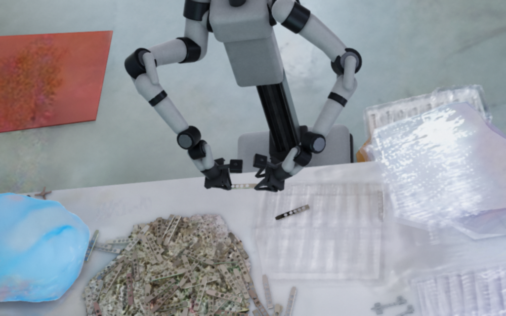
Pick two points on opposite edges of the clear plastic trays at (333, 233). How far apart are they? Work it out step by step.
Physical size ≈ 45.9 cm
Endpoints: (249, 233), (387, 233)
Apparent size = 387 − 249 = 138 px
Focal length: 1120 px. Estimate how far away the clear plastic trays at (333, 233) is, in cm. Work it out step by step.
Depth = focal length × physical size ÷ apparent size = 1120 × 45.9 ÷ 138 = 372.5 cm
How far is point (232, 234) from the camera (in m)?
3.717
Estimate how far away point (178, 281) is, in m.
3.638
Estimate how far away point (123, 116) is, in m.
5.134
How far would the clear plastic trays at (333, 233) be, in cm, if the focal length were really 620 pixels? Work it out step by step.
Depth = focal length × physical size ÷ apparent size = 620 × 45.9 ÷ 138 = 206.2 cm
